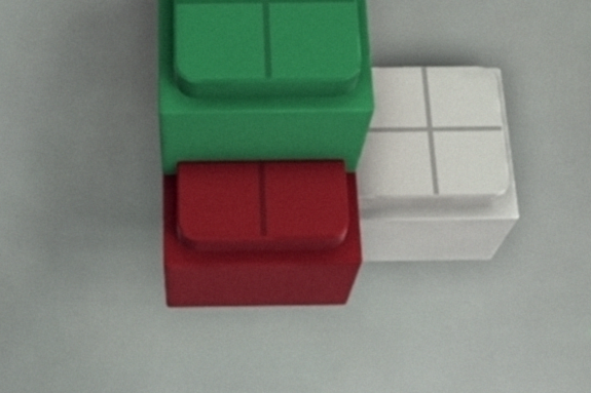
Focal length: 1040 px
Q1. Jaw opening for the red toy brick @ x=268, y=256?
A1. Approx. 3.1 cm.

Q2. What's the z-distance of the green toy brick @ x=248, y=87 from the camera?
A2. Approx. 14.8 cm.

